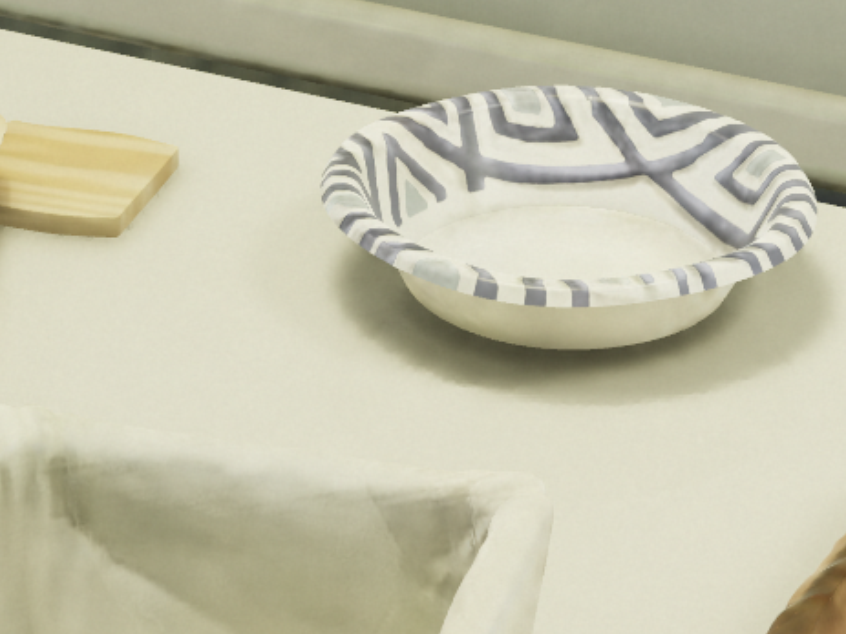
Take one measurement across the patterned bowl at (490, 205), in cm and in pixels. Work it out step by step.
True size ≈ 14.7 cm
Opposite edges: (331, 217), (816, 217)
Apparent size = 816 − 331 = 485 px
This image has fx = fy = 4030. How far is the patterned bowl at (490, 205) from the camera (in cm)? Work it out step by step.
Distance from the camera = focal length × true size / apparent size = 4030 × 14.7 / 485 = 122.1 cm
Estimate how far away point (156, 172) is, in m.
1.304
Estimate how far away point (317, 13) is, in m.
1.467
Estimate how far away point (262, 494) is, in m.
0.967
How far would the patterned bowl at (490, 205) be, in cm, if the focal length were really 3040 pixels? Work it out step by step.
Distance from the camera = focal length × true size / apparent size = 3040 × 14.7 / 485 = 92.1 cm
